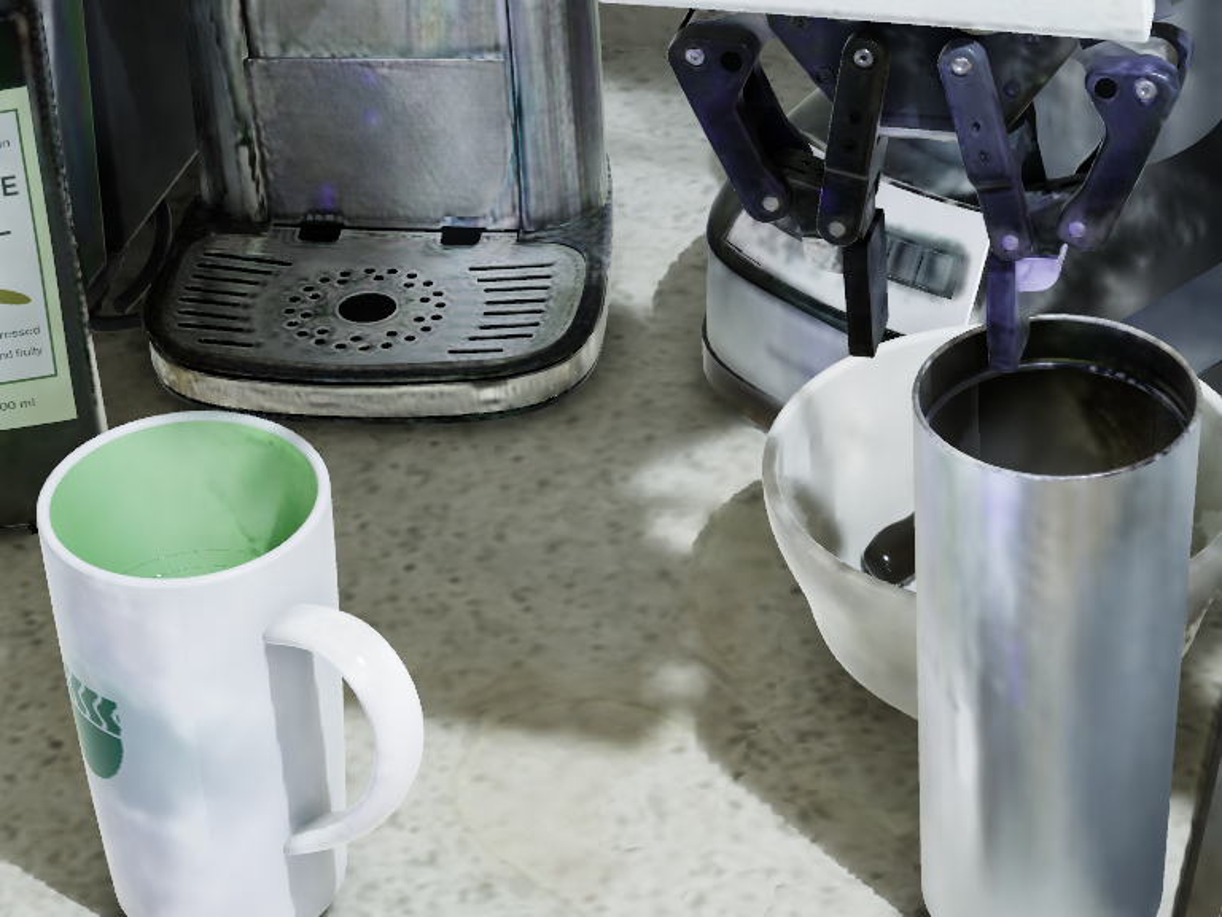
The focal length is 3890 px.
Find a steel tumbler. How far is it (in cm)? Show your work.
Location: (1074, 610)
Opposite edges: (916, 615), (1185, 615)
Apparent size = 1185 − 916 = 269 px
Actual size ≈ 7.6 cm
Depth = focal length × actual size ÷ apparent size = 3890 × 7.6 ÷ 269 = 109.9 cm
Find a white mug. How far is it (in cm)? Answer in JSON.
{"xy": [226, 631], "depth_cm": 110.2}
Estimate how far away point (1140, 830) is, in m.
1.134
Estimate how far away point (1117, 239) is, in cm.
132.9
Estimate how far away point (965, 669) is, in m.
1.098
